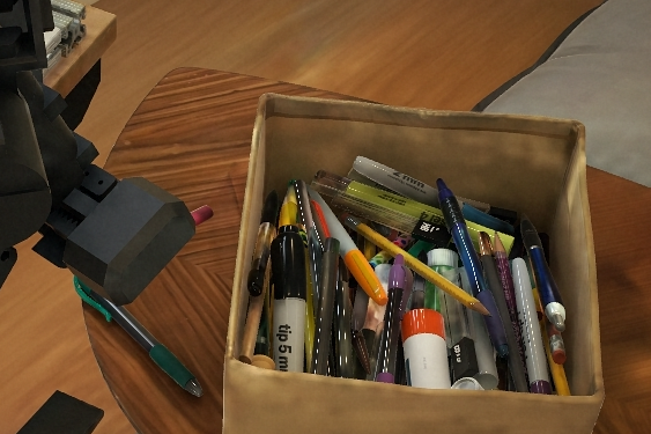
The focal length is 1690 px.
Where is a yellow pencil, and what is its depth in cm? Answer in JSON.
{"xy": [414, 263], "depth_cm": 103.0}
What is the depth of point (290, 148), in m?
1.077
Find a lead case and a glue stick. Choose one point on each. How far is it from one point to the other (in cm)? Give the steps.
Lead case: pixel (375, 211), depth ≈ 106.3 cm
Glue stick: pixel (414, 333), depth ≈ 98.8 cm
Difference across the image ≈ 7.7 cm
Depth difference = 106.3 - 98.8 = 7.5 cm
Total distance = √(difference across the image² + depth difference²) = √(7.7² + 7.5²) = 10.7 cm
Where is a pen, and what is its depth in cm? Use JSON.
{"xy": [394, 295], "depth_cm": 100.9}
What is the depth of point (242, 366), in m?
0.887
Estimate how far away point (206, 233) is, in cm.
111.1
